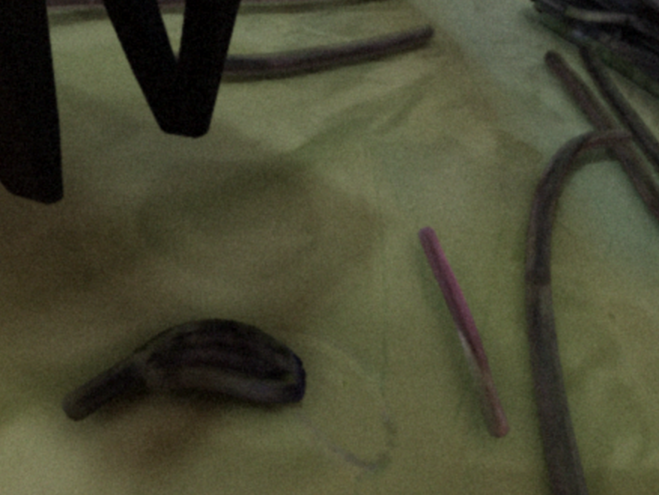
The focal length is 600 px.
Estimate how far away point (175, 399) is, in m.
0.144
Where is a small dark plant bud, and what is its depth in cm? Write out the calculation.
Location: (262, 366)
Edge pixels: (99, 373), (297, 357)
Apparent span = √((297 − 99)² + (373 − 357)²) = 199 px
True span ≈ 4.7 cm
Distance = focal length × true span ÷ apparent span = 600 × 4.7 ÷ 199 = 14.2 cm
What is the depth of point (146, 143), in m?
0.204
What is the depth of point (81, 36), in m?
0.237
